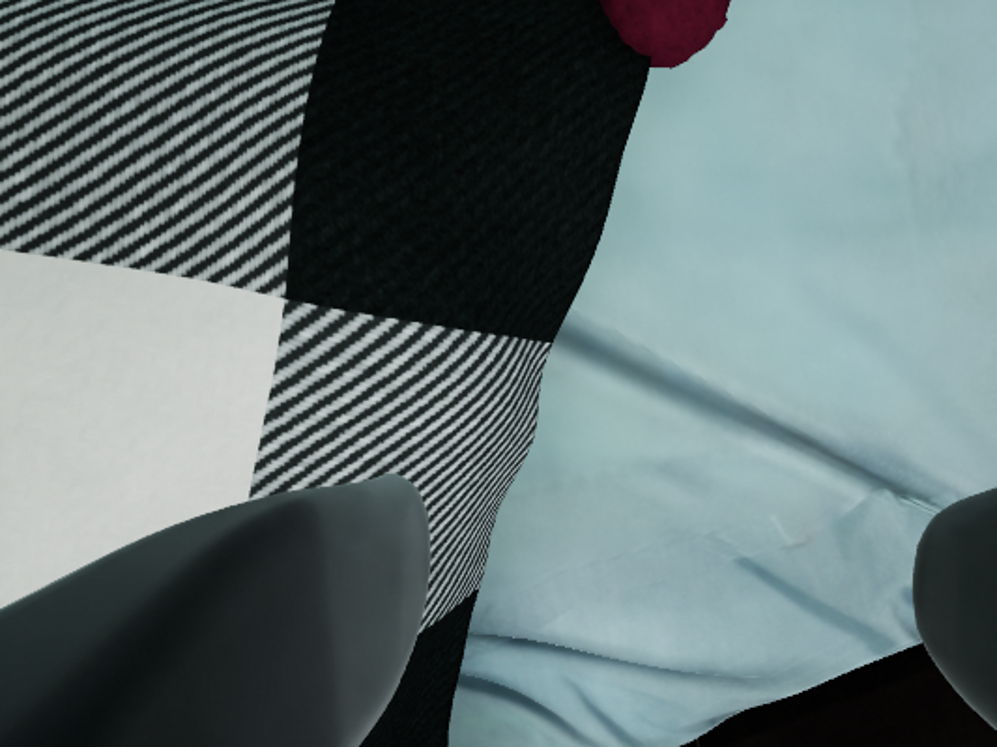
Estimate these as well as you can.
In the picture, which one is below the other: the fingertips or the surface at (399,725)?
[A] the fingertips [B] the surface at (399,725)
[B] the surface at (399,725)
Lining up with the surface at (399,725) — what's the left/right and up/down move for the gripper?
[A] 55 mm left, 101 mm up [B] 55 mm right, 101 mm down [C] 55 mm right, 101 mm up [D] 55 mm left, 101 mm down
[D] 55 mm left, 101 mm down
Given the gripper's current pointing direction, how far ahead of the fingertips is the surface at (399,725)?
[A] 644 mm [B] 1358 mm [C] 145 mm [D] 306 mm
[C] 145 mm
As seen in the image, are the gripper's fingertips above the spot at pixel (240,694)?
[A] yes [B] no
[A] yes
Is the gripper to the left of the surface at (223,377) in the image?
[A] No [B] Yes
[A] No
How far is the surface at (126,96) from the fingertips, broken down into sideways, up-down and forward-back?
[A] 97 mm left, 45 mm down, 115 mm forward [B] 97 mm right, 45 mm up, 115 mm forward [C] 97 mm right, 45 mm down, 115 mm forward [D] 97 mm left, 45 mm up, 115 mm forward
[D] 97 mm left, 45 mm up, 115 mm forward
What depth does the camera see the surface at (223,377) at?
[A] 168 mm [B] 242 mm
[B] 242 mm
